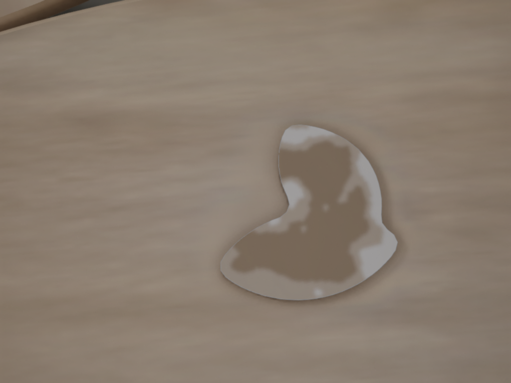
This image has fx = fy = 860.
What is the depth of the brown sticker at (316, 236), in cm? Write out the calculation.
Physical size ≈ 6.1 cm
Endpoints: (286, 299), (359, 150)
Apparent size = √((359 − 286)² + (299 − 150)²) = 166 px
Depth = focal length × physical size ÷ apparent size = 860 × 6.1 ÷ 166 = 31.6 cm
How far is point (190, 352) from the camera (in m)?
0.292
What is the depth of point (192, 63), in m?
0.333
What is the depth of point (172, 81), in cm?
33.1
